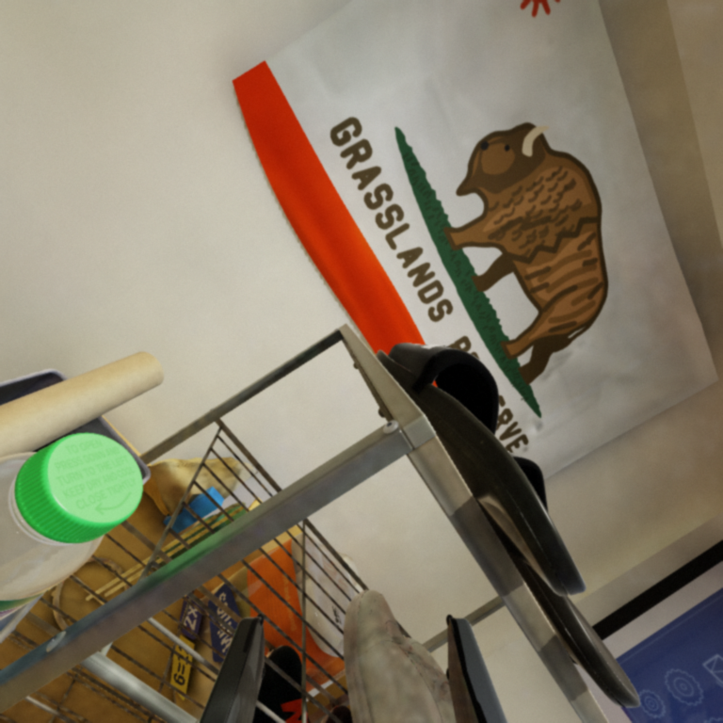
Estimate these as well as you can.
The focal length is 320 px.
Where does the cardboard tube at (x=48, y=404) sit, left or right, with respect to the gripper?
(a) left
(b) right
a

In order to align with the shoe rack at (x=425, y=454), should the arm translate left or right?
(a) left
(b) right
b

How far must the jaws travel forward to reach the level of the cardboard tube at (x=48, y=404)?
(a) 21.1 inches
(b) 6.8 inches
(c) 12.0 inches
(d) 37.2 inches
b

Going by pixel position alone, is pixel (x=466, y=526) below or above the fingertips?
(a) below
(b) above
b

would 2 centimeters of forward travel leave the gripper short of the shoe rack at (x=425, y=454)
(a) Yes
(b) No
a

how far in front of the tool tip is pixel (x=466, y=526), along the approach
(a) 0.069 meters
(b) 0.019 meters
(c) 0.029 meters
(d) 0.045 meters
a

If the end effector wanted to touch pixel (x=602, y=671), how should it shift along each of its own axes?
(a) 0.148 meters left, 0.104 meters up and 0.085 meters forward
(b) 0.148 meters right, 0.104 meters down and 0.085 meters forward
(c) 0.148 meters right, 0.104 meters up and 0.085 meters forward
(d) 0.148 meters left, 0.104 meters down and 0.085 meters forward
b

